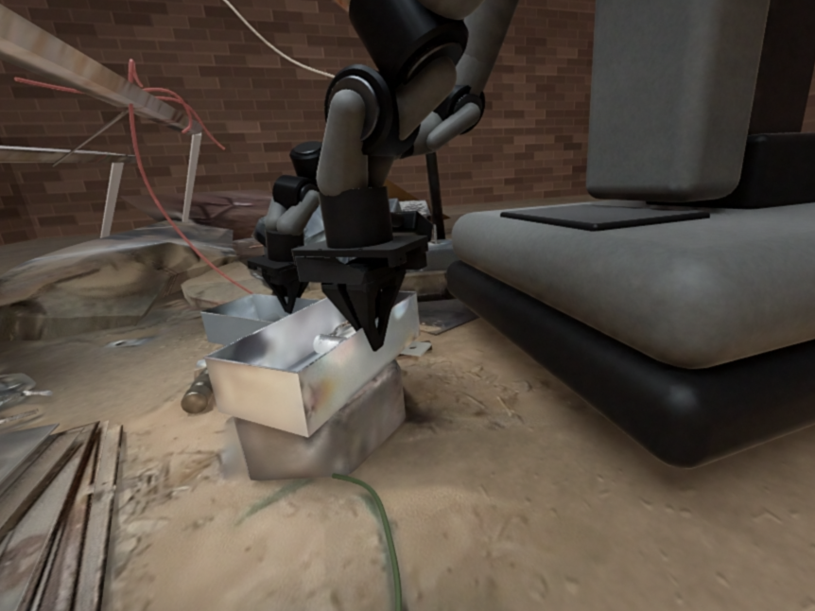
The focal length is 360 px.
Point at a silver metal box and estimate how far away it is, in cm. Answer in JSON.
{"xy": [314, 356], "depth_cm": 39.0}
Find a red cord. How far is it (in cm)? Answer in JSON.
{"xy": [132, 122], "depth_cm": 56.0}
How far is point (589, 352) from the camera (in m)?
0.314
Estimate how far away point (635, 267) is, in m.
0.268
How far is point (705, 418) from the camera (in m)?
0.234
